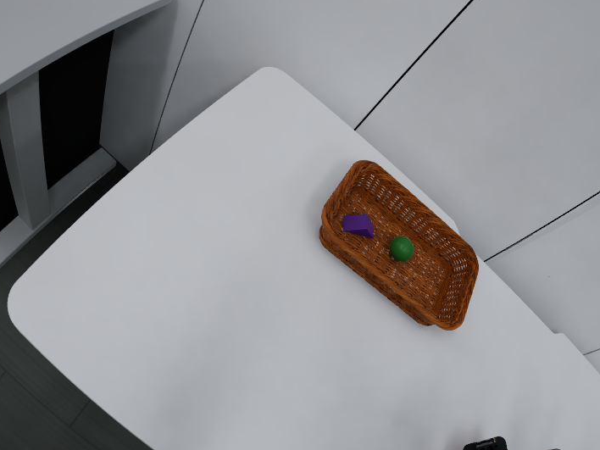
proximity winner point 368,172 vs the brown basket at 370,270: The brown basket at 370,270.
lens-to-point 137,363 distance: 19.4 inches.
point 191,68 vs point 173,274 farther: Point 191,68.
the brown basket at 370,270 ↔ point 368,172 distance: 7.5 inches.
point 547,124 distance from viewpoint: 25.3 inches.
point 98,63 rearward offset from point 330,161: 8.9 inches.
